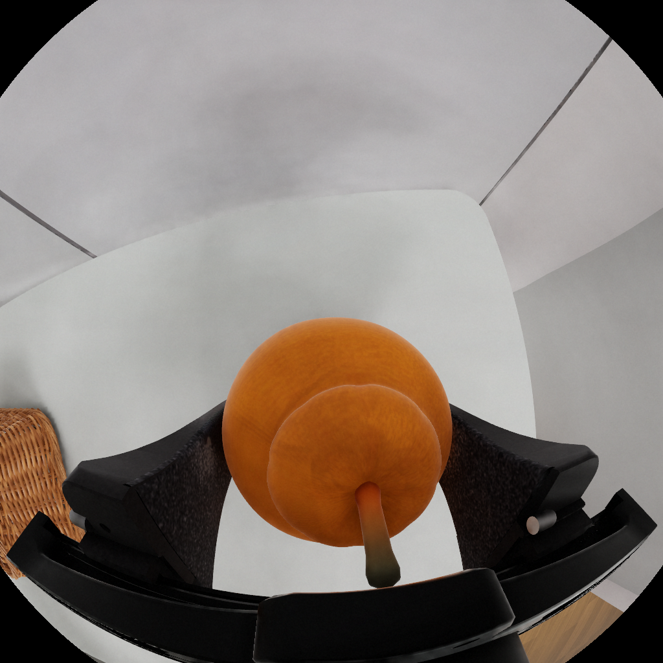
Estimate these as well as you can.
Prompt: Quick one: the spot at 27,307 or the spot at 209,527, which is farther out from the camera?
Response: spot at 27,307

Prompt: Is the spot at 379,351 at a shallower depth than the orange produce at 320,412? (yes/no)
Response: no

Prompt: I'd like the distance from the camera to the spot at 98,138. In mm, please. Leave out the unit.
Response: 91

